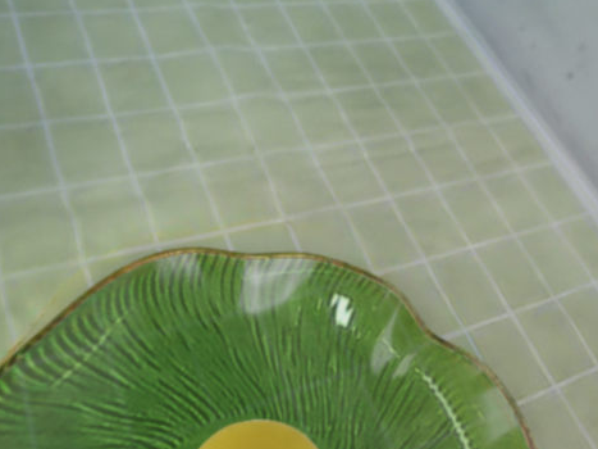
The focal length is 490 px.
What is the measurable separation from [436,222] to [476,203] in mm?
37

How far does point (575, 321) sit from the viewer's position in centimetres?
29.4

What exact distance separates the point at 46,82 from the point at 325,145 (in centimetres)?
16.8

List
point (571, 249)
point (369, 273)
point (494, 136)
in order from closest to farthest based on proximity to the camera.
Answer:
point (369, 273)
point (571, 249)
point (494, 136)

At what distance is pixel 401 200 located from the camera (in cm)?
30.6

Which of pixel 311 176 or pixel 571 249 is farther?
pixel 571 249

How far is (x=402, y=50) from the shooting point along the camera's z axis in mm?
384

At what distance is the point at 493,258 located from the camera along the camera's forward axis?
0.302 metres

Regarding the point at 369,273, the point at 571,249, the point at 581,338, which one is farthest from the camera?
the point at 571,249

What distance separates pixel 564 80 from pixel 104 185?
321 mm

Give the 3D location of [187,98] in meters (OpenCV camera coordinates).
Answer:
(-0.069, -0.077, 0.303)

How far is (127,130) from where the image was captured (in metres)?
0.278

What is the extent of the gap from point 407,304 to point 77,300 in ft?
0.458

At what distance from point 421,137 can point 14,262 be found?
0.257 m

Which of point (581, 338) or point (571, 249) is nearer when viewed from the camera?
point (581, 338)

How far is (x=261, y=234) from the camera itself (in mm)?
267

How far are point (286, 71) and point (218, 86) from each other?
0.168 ft

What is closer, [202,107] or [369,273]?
[369,273]

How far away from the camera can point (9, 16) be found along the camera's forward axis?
299 mm

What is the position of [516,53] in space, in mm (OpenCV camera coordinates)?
(165, -129, 396)

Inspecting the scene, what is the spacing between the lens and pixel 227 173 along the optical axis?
0.924 feet

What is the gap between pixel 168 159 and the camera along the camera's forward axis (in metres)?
0.276

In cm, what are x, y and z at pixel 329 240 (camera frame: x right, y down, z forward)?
(1.7, 1.0, 27.7)
